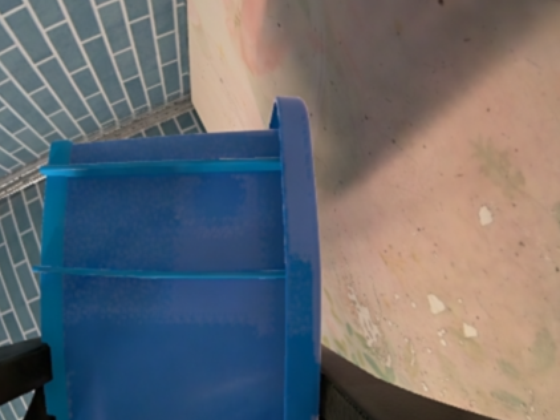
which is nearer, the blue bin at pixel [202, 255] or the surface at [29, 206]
The blue bin at pixel [202, 255].
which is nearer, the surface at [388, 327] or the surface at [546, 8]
The surface at [546, 8].
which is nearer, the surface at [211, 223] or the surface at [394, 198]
The surface at [211, 223].
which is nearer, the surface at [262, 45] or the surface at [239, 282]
The surface at [239, 282].
